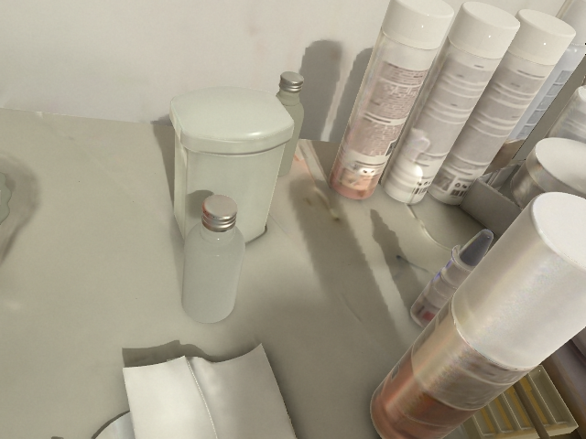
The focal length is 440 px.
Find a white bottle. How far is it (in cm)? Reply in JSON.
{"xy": [458, 78], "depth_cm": 35.5}
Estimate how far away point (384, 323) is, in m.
0.343
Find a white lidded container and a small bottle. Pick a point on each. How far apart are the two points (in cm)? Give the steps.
White lidded container: pixel (266, 125), depth ≈ 29.9 cm
Small bottle: pixel (209, 260), depth ≈ 26.3 cm
Difference in the image plane ≈ 9.4 cm
Depth difference = 29.9 - 26.3 = 3.6 cm
Total distance = sqrt(difference in the image plane^2 + depth difference^2) = sqrt(9.4^2 + 3.6^2) = 10.1 cm
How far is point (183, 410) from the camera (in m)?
0.252
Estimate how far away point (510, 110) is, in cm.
38.2
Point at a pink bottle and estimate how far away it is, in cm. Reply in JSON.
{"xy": [429, 410], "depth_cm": 23.6}
